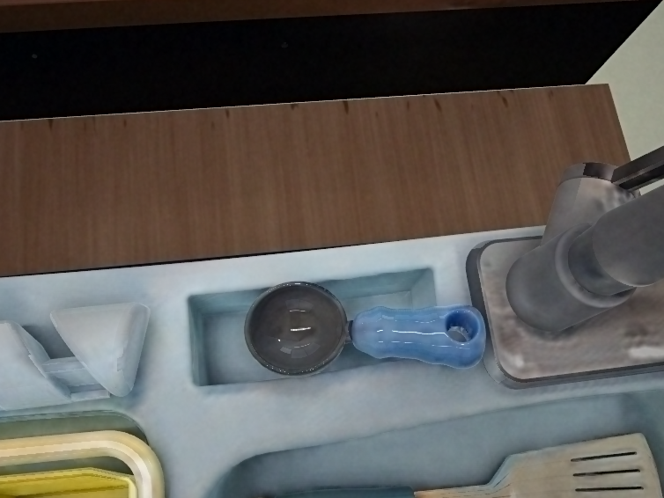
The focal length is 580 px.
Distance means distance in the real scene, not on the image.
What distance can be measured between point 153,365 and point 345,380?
69 mm

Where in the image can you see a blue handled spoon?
(282, 317)

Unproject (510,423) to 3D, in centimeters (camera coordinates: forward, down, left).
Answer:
(27.1, 8.1, -8.3)

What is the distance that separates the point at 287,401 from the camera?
0.680 feet

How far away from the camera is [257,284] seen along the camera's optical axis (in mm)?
218

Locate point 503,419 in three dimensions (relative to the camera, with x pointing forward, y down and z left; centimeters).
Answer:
(27.2, 8.0, -8.0)

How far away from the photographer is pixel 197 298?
222 mm

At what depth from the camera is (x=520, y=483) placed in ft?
0.846

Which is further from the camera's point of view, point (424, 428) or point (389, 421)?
point (424, 428)

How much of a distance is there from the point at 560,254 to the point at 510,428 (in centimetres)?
12.2

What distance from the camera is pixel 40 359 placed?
193 millimetres

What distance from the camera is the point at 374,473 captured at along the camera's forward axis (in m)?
0.259

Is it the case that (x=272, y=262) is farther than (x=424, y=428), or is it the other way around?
(x=424, y=428)

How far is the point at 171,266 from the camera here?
217 millimetres

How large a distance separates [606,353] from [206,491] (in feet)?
0.499

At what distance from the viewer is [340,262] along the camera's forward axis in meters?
0.224

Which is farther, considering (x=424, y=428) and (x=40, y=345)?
(x=424, y=428)

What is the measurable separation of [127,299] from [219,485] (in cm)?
8.0
